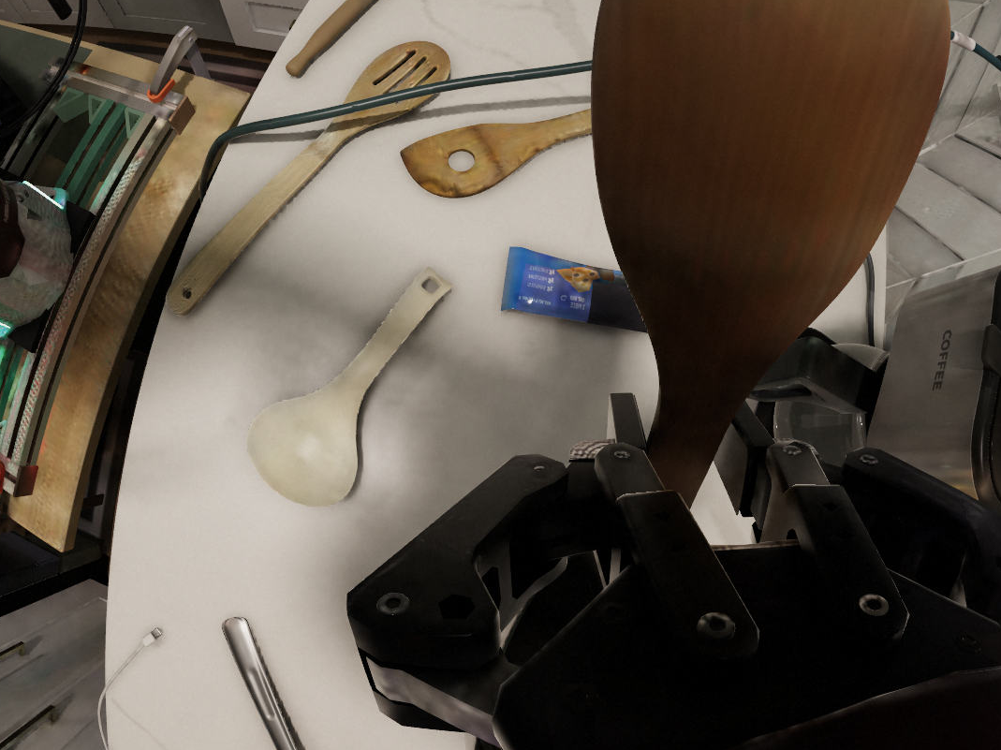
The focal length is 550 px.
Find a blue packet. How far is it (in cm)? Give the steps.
Position in the image: (584, 296)
Edges: (573, 320), (582, 264)
Apparent size = sqrt((582 - 573)^2 + (320 - 264)^2) = 57 px
Physical size ≈ 4.4 cm
Depth = focal length * physical size / apparent size = 550 * 4.4 / 57 = 42.5 cm
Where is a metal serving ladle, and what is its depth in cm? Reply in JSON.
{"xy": [239, 643], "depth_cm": 31.1}
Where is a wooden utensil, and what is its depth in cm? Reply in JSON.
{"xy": [713, 42], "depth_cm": 7.1}
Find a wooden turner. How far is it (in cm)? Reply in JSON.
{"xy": [491, 157], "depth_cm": 41.1}
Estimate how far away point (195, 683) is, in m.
0.298
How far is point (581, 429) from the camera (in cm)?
40.9
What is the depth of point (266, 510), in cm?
33.8
